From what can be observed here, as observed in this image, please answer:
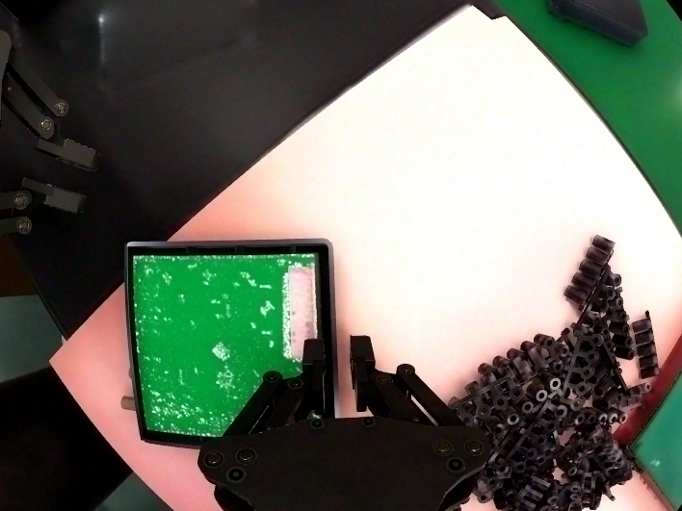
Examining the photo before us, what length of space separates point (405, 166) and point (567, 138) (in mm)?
118

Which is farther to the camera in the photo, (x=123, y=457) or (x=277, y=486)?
(x=123, y=457)

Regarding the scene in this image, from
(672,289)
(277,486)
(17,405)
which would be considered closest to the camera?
(277,486)

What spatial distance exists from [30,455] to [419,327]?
25.7cm

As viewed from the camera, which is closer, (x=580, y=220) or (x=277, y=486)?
(x=277, y=486)

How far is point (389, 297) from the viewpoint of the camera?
0.696 feet

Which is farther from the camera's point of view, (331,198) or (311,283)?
(331,198)

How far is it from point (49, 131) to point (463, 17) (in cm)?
25.4

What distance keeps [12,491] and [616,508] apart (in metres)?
0.42

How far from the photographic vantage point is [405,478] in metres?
0.10

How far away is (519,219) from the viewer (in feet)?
0.71

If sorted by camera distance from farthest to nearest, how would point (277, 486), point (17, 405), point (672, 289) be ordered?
point (672, 289) → point (17, 405) → point (277, 486)

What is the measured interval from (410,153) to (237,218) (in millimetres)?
106

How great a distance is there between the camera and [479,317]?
8.42 inches

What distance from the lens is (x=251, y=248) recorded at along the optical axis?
20.8cm

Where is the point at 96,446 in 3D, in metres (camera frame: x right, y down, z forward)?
(-0.184, 0.151, 0.230)

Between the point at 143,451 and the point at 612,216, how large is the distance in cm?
34.7

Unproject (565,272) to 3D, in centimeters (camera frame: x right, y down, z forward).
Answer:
(14.2, 1.4, 21.6)

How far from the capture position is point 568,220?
217 millimetres

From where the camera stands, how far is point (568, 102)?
0.719ft

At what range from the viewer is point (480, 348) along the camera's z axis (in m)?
0.21

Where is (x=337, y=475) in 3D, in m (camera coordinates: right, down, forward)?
(-0.001, 0.064, 0.100)

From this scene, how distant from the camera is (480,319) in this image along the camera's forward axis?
214 millimetres
